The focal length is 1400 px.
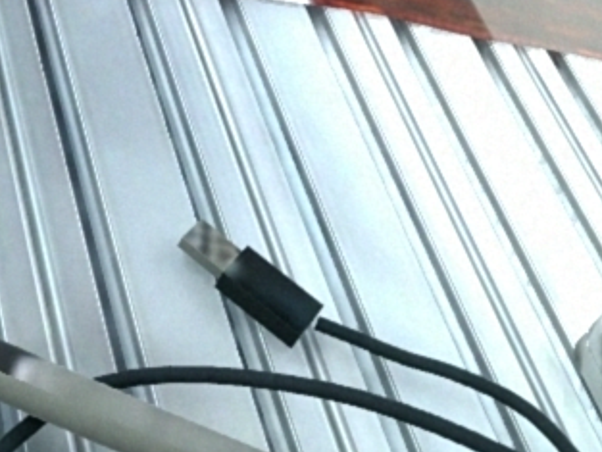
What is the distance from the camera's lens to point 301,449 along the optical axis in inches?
15.34

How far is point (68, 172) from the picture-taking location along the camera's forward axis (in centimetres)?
42.5

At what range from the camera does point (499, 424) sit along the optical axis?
17.67 inches

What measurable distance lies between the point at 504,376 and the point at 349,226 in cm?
7.0

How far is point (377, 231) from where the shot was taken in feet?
1.553

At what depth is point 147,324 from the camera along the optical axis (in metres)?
0.395

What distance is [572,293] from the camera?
49.9 centimetres

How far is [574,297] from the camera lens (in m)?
0.498

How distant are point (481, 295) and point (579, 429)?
2.16 inches

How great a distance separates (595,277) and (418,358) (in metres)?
0.120

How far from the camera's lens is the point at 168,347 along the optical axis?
15.47 inches

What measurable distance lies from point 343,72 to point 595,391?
6.38 inches

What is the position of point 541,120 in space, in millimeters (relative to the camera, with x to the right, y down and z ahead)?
(95, -42, 572)

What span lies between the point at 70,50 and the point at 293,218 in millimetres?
94

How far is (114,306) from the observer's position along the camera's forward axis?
41.0cm

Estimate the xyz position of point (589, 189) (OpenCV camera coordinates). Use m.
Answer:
(0.110, -0.014, 0.552)

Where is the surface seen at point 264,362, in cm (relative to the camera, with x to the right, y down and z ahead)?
(-1.1, 4.0, 40.9)

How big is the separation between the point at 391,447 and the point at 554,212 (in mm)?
144
